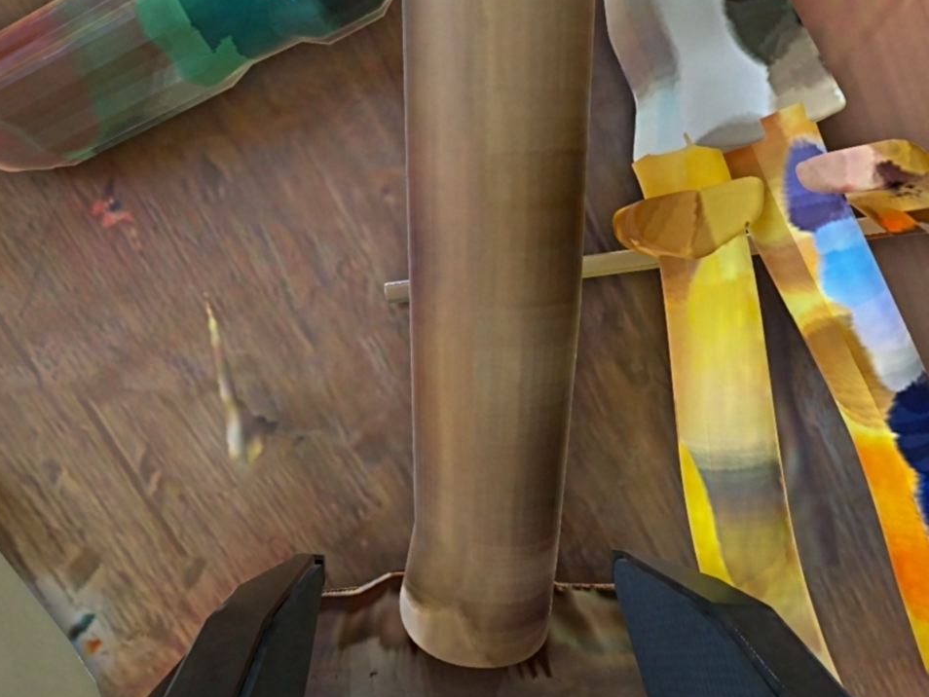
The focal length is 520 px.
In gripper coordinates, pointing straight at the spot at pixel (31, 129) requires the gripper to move up.
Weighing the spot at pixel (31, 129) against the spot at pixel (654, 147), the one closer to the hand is the spot at pixel (654, 147).
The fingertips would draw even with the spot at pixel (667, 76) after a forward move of 1.7cm.
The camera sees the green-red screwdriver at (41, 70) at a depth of 8.5cm.
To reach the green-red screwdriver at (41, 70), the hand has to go left.
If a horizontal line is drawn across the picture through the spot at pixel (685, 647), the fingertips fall above it.
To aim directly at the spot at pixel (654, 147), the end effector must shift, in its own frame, up.
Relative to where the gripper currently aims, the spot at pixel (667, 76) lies 3.4cm to the right and 8.4cm up.
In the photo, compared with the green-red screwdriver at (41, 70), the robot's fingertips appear lower.
